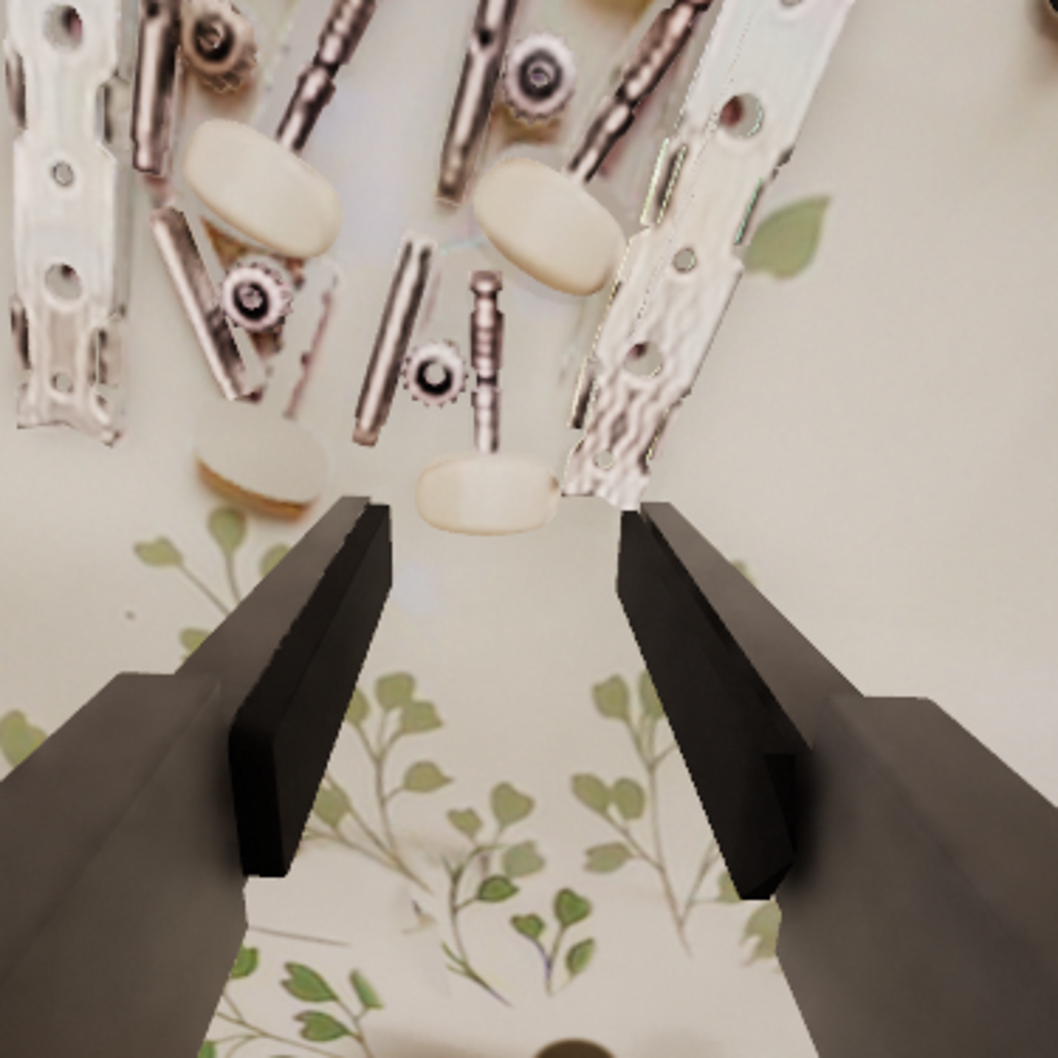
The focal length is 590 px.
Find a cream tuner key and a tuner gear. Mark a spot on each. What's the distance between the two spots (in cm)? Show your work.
Cream tuner key: at (475, 506), depth ≈ 9.4 cm
Tuner gear: at (554, 94), depth ≈ 8.1 cm
Gap across the image ≈ 5.9 cm
Depth gap = 9.4 - 8.1 = 1.3 cm
Distance = √(gap across the image² + depth gap²) = √(5.9² + 1.3²) = 6.0 cm
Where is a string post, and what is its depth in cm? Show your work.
Position in the image: (416, 263)
Edges: (364, 445), (422, 231)
Apparent size = √((422 - 364)² + (445 - 231)²) = 222 px
True size ≈ 3.4 cm
Depth = focal length × true size / apparent size = 590 × 3.4 / 222 = 9.0 cm
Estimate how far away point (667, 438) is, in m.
0.094
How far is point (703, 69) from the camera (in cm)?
8.0
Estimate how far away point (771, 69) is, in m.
0.079
